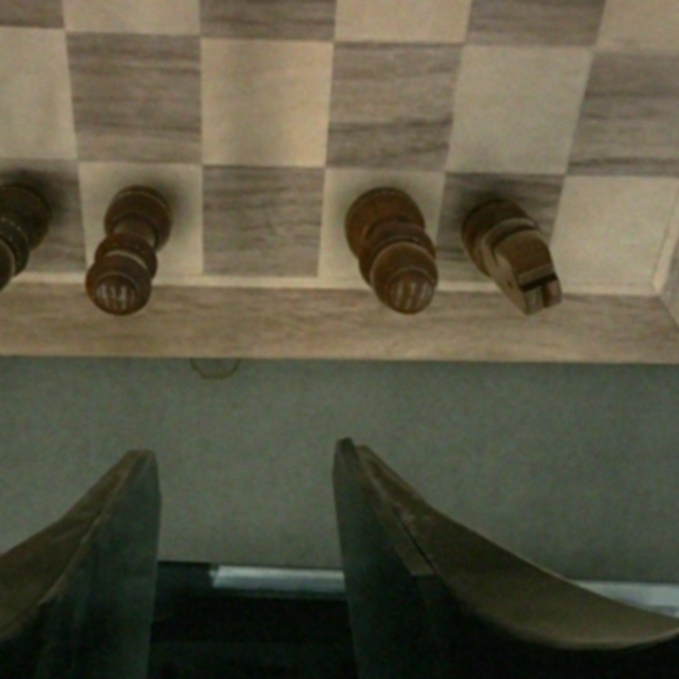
distance, fingertips to the dark chess knight	8.7 cm
distance, fingertips to the surface at (76, 73)	10.3 cm
distance, fingertips to the surface at (387, 294)	5.3 cm
